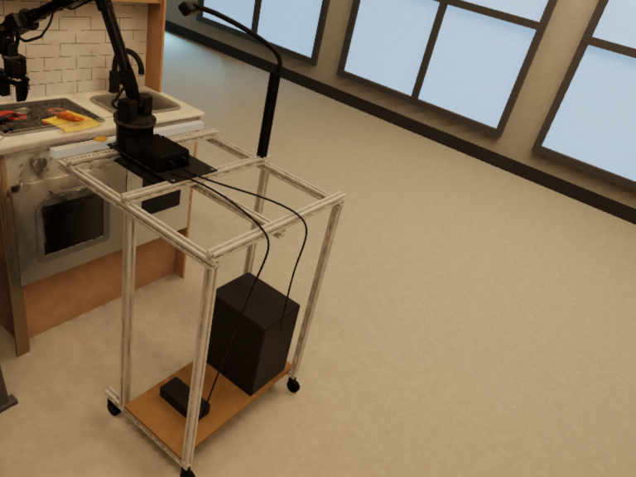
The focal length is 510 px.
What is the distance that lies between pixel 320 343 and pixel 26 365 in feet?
3.074

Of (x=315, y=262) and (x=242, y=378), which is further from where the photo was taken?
(x=315, y=262)

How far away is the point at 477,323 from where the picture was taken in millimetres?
2183

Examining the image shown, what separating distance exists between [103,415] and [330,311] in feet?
2.986

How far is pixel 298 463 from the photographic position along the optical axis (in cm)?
143.1

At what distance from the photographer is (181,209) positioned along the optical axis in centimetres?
182.6

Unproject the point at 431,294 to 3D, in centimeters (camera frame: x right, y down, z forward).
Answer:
(50.6, 25.0, 229.7)

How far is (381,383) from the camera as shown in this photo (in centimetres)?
176.0

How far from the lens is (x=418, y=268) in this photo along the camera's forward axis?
2464mm

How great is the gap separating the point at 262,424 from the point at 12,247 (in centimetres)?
84.5

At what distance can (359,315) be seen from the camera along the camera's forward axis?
205.5 cm

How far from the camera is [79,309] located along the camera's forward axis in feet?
5.632

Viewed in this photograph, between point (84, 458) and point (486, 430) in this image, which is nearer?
point (84, 458)

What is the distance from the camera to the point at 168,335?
1.740 m

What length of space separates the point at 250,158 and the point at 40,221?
0.591 meters

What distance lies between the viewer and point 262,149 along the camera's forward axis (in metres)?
1.371

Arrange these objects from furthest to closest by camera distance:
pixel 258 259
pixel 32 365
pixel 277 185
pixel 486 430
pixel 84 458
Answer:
pixel 277 185 > pixel 258 259 > pixel 486 430 > pixel 32 365 > pixel 84 458

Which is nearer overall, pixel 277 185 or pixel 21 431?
pixel 21 431

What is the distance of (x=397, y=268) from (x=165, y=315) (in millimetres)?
1103

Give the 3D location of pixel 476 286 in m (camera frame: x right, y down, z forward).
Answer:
(0.753, 0.230, 2.434)

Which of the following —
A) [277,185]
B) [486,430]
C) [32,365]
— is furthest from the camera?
[277,185]

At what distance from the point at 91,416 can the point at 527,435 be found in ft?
4.472

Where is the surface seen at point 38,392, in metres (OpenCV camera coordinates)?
(-0.788, 0.436, 1.446)
